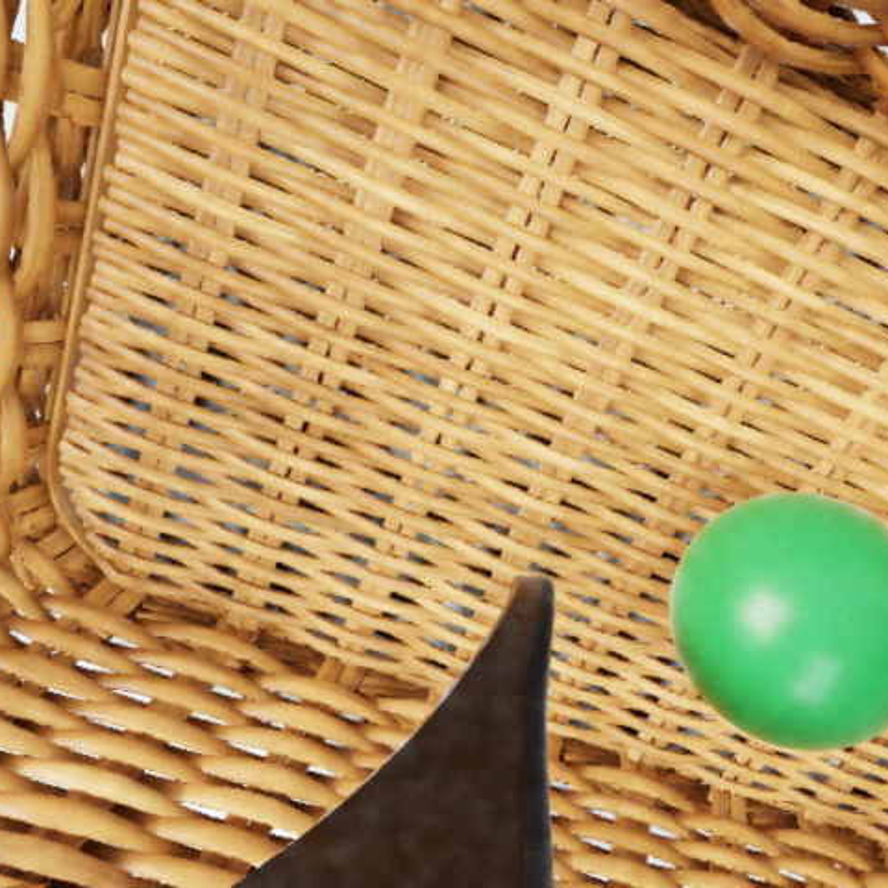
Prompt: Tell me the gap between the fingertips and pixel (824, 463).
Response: 1.5 inches

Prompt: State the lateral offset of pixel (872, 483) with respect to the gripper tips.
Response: 1.0 inches to the right

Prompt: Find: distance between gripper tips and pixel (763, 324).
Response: 2.1 inches

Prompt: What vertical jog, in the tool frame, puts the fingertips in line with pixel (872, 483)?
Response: 0.5 inches up

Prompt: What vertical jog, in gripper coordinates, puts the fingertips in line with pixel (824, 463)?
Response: 0.7 inches up

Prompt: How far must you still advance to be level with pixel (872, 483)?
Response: 1.2 inches

